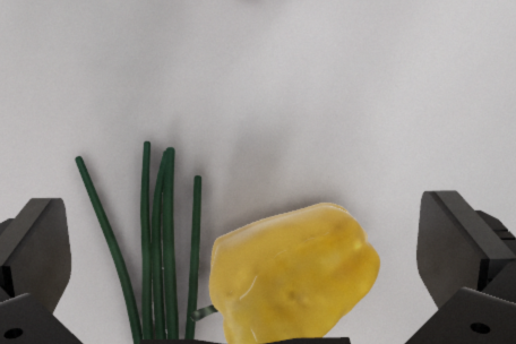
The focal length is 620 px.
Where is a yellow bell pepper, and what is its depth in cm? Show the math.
Pixel: (284, 260)
Edge pixels: (211, 300), (377, 254)
Size in the image = √((377 − 211)² + (300 − 254)²) = 172 px
True size ≈ 8.8 cm
Distance from the camera = focal length × true size ÷ size in the image = 620 × 8.8 ÷ 172 = 31.7 cm
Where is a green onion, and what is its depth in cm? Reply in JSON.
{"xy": [170, 291], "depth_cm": 36.1}
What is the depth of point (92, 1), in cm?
31.9
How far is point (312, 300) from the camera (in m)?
0.311
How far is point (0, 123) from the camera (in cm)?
34.2
